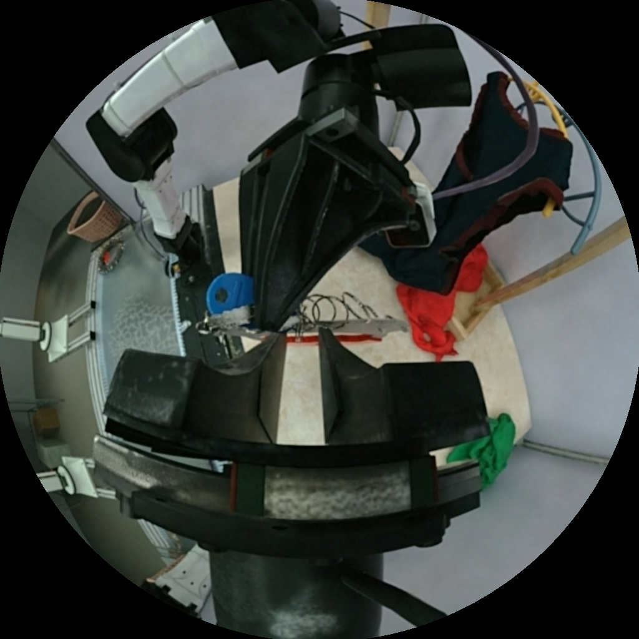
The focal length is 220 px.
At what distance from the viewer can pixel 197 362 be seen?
35 millimetres

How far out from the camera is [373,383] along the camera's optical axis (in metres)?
0.04

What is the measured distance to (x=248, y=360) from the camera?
0.08 meters

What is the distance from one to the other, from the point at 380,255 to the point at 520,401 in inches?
24.17

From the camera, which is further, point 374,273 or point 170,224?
point 374,273

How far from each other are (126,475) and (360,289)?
0.52 metres

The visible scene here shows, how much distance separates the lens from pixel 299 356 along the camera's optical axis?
480 mm

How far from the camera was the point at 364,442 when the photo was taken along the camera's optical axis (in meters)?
0.04

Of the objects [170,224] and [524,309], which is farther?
[524,309]

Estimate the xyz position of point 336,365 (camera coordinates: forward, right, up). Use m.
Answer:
(0.083, 0.007, -0.018)

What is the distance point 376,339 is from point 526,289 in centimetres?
37.2

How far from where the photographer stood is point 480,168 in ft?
0.77

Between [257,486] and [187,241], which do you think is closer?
[257,486]

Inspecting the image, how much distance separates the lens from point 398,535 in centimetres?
1.8

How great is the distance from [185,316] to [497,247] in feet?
2.84

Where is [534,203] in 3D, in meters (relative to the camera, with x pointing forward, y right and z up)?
(0.143, 0.247, 0.134)

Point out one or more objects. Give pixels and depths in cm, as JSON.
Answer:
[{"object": "wooden clothes rack", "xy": [470, 307], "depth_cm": 49.4}, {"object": "blue key tag", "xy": [240, 296], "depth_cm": 9.0}, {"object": "dusty pink basket", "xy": [92, 223], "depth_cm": 45.3}]

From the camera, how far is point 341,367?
0.08 m
